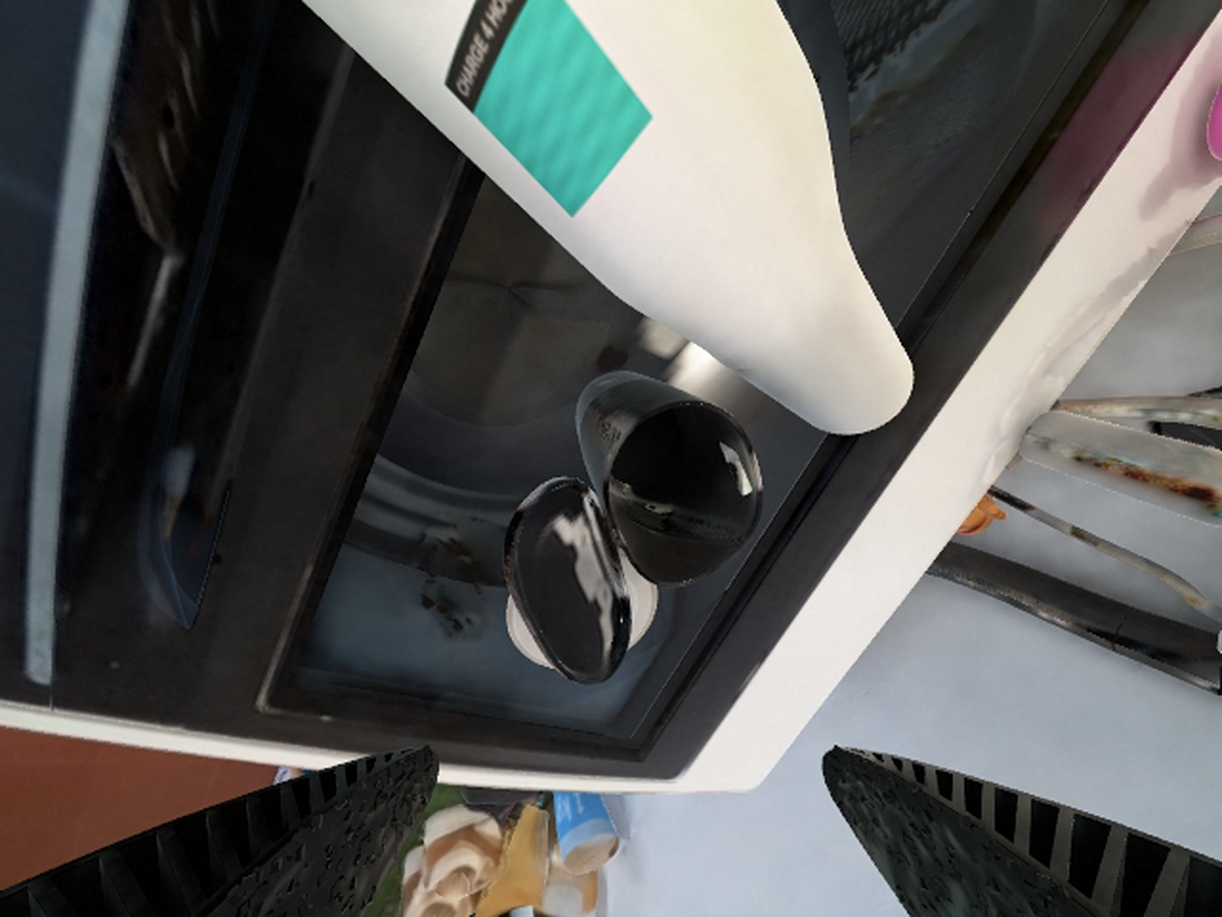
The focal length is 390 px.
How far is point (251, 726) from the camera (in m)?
0.185
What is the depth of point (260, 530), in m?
0.158
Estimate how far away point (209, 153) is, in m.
0.145
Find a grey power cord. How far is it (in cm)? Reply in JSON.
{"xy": [1182, 591], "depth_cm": 23.6}
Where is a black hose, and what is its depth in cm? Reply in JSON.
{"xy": [1074, 606], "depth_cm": 31.0}
